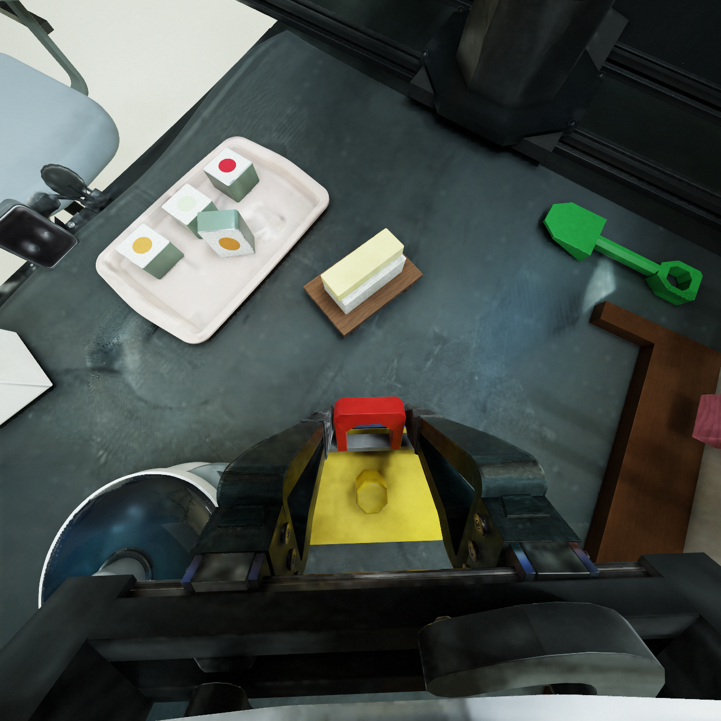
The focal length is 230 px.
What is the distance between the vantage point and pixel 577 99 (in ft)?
0.880

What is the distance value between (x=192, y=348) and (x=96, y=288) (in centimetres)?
12.6

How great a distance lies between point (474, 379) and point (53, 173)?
0.468 meters

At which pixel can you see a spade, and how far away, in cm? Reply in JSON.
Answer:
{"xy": [573, 231], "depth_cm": 25.1}

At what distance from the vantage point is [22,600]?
0.187 metres

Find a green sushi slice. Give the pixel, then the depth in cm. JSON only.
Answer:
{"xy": [230, 229], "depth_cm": 21.2}

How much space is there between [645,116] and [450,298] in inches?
15.02

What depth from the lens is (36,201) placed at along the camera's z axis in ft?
0.744

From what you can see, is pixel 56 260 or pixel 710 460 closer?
pixel 710 460

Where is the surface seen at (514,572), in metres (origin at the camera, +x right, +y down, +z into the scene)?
(0.036, 0.050, 0.054)

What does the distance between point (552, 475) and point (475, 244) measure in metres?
0.247

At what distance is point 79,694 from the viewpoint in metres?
0.043

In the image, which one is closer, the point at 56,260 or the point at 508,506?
the point at 508,506

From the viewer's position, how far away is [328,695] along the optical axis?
17.9 centimetres

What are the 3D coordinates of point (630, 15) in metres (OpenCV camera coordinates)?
(0.351, -0.448, 0.299)

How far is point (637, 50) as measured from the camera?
29.8cm

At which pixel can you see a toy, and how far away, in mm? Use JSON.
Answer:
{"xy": [369, 411], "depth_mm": 125}

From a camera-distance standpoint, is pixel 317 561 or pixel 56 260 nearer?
pixel 317 561

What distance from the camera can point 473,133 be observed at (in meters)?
0.289

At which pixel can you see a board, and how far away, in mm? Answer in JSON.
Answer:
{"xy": [319, 295], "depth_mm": 229}

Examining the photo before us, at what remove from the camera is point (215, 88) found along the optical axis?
294 mm
